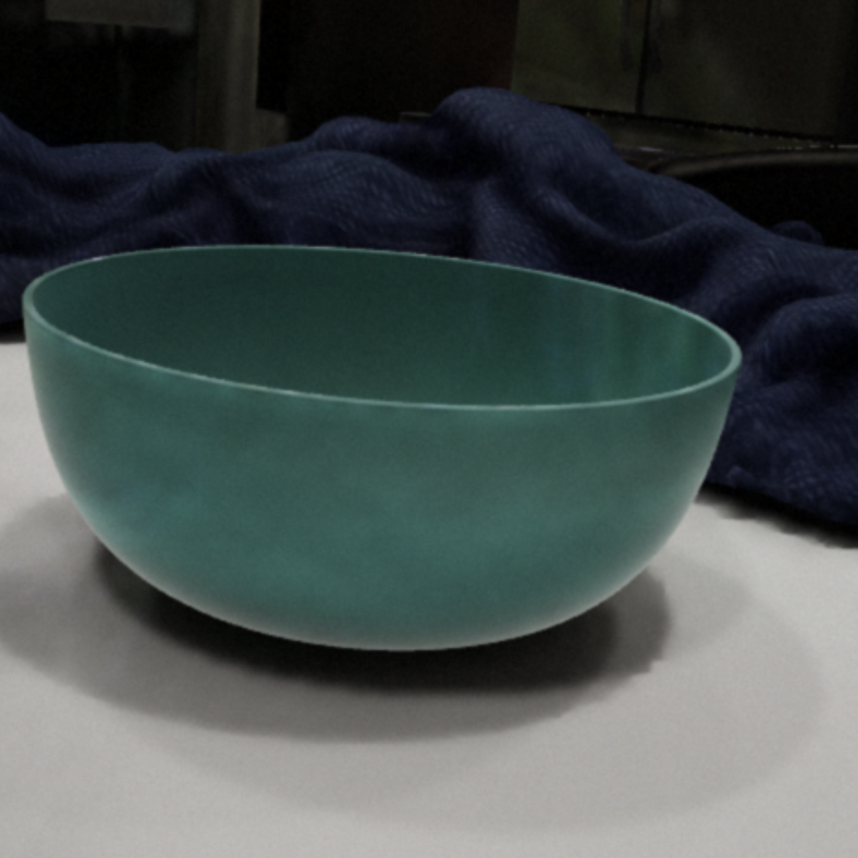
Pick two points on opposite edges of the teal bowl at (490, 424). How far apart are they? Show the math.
True size ≈ 14.0 cm
Edges: (40, 419), (703, 479)
Size in the image = sqrt((703 - 40)^2 + (479 - 419)^2) = 666 px
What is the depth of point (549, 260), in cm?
55.3
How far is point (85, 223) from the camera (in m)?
0.581
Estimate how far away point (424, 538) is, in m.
0.258
